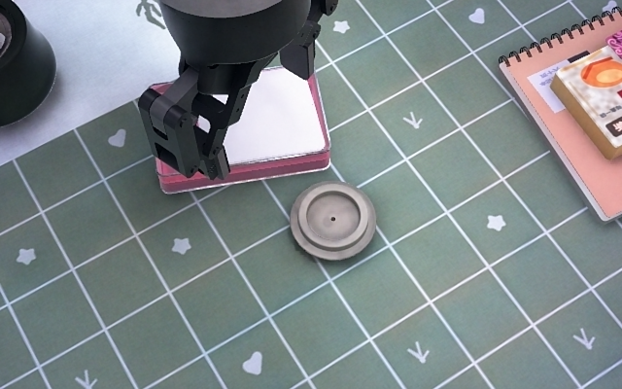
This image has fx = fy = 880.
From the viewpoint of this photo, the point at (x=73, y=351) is 579 millimeters away.
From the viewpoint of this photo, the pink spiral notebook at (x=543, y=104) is 656 millimeters away.
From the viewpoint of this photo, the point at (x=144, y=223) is 620 millimeters away.
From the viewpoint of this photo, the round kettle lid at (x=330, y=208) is 613 millimeters away.
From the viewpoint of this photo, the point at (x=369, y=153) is 647 millimeters away.
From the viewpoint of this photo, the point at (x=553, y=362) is 578 millimeters away.
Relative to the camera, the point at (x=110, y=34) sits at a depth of 693 millimeters.
